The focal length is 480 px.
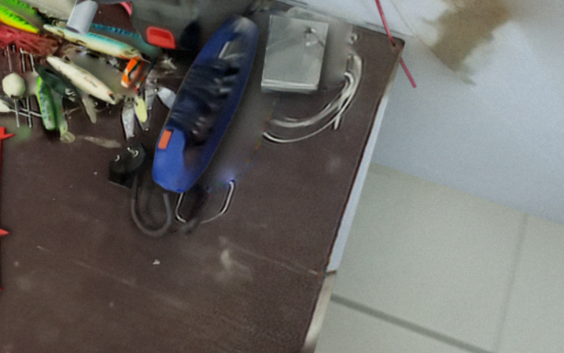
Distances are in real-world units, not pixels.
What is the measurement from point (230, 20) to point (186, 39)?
2.10 inches

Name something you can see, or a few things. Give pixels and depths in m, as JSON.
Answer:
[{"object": "round white float", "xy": [11, 84], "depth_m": 0.520}, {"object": "clear plastic box", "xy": [284, 61], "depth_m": 0.531}]

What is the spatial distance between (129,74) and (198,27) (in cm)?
9.6

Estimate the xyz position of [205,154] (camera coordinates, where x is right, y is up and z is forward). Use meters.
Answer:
(-0.079, 0.023, 0.486)

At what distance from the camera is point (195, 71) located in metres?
0.496

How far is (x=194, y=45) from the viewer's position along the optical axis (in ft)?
1.714

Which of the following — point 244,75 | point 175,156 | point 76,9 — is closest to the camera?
point 76,9

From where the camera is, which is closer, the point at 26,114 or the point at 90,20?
the point at 90,20

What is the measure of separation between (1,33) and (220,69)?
28.3 centimetres

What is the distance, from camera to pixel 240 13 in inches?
21.90

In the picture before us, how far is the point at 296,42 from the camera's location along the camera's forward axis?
0.536 metres

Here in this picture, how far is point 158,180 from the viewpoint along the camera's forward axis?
0.477 meters

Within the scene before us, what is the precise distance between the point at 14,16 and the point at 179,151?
10.86 inches

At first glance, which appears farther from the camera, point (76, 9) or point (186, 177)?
point (186, 177)

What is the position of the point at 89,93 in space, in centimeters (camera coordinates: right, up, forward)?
(-22.1, 9.5, 53.0)

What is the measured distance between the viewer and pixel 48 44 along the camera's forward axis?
54.5 cm

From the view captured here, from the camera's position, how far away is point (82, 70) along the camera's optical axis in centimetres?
52.7

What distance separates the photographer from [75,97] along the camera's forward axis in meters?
0.528
